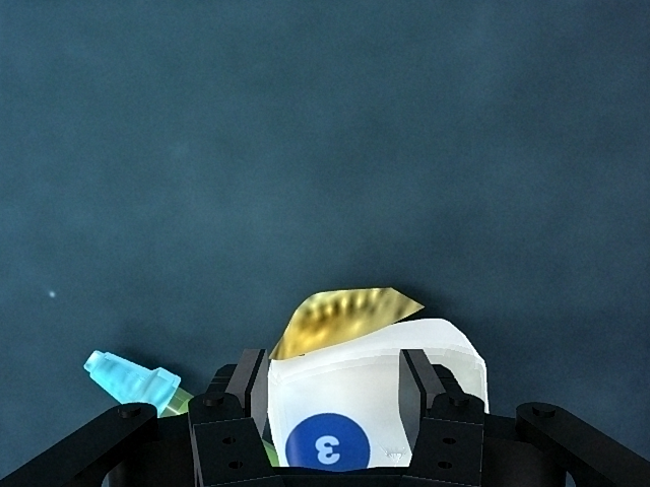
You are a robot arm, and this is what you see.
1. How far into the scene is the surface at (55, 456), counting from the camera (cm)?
12 cm.
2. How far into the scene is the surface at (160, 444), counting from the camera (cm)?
13 cm.
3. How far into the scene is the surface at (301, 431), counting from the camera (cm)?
25 cm.
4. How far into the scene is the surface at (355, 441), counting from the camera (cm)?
25 cm.
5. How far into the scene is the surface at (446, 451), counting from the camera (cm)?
11 cm.
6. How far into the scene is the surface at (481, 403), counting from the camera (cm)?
14 cm.
